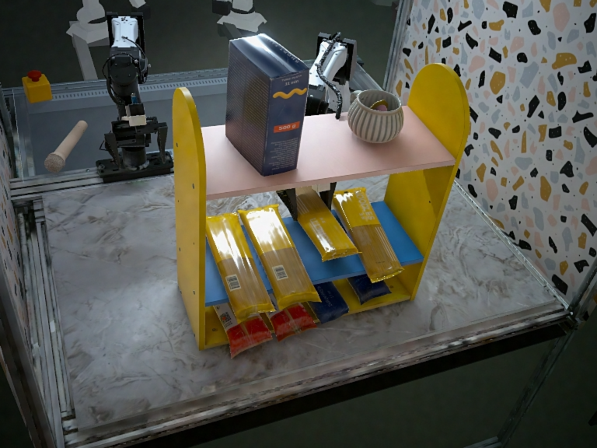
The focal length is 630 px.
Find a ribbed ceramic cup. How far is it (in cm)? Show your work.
Location: (385, 123)
Endpoints: (347, 116), (404, 116)
Apparent size = 404 - 347 = 57 px
Actual size ≈ 10.6 cm
Distance = focal length * actual size / apparent size = 630 * 10.6 / 57 = 117.2 cm
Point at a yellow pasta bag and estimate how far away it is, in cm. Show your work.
Location: (284, 264)
Endpoints: (261, 263), (295, 248)
Apparent size = sqrt((295 - 261)^2 + (263 - 248)^2) = 37 px
Actual size ≈ 8.0 cm
Distance = focal length * actual size / apparent size = 630 * 8.0 / 37 = 136.2 cm
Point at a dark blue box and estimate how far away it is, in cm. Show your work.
Location: (256, 127)
Endpoints: (261, 175), (270, 38)
Apparent size = sqrt((270 - 261)^2 + (175 - 38)^2) = 137 px
Actual size ≈ 23.0 cm
Distance = focal length * actual size / apparent size = 630 * 23.0 / 137 = 105.8 cm
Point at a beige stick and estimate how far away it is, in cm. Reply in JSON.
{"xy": [54, 163], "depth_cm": 166.2}
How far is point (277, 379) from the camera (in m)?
1.288
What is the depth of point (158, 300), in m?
1.395
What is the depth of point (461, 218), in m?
1.716
